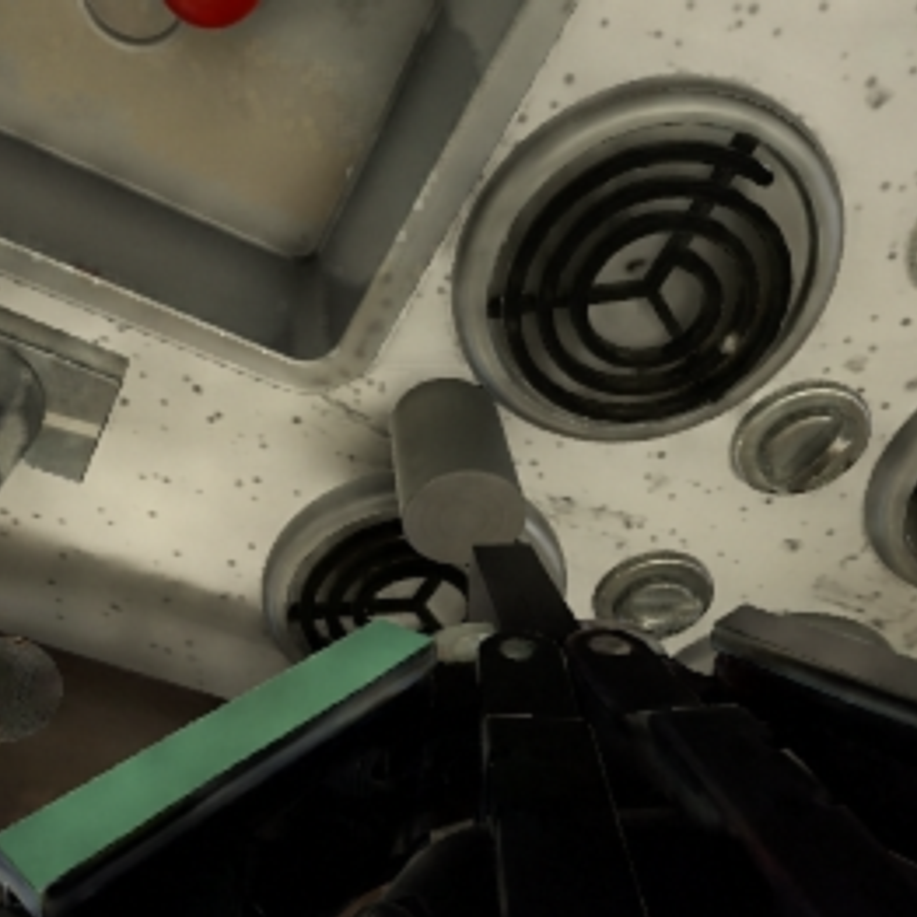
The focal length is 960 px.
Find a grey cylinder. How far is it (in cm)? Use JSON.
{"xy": [439, 446], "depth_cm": 33.3}
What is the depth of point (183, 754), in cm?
9.7
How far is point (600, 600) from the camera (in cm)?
43.3
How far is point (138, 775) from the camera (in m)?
0.094
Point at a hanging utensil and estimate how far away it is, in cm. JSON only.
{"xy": [26, 687], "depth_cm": 35.1}
